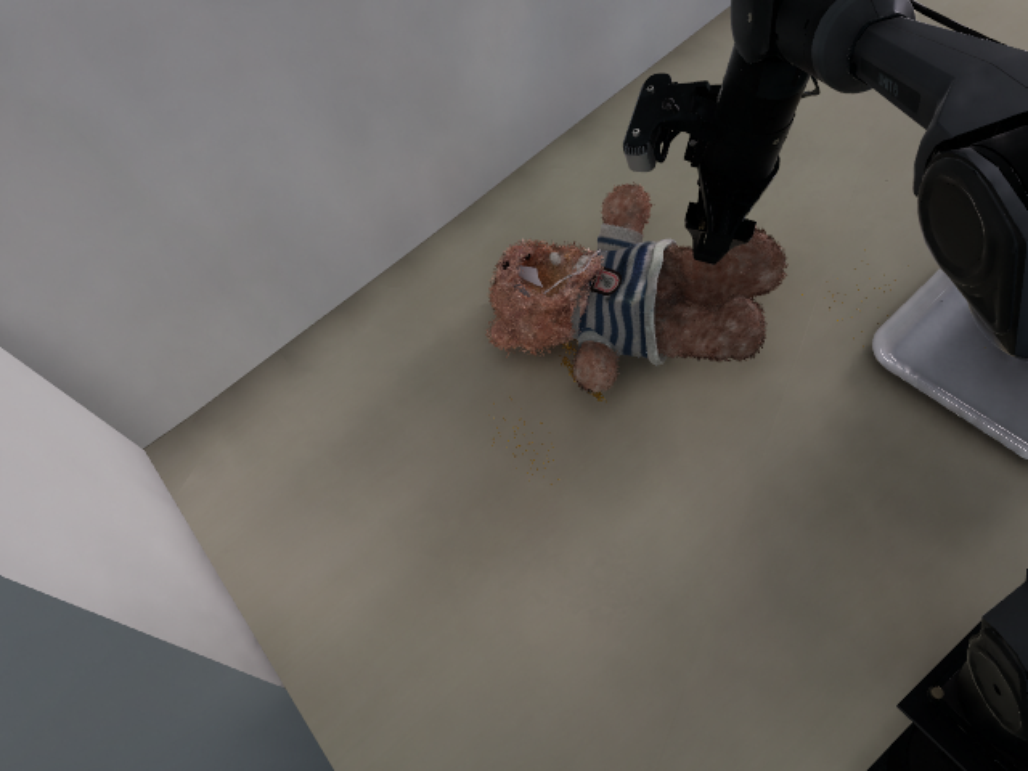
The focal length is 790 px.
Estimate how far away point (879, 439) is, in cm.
72.2
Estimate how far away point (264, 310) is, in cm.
87.6
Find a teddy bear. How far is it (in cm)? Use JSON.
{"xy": [625, 301], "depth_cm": 75.6}
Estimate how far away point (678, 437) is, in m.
0.764
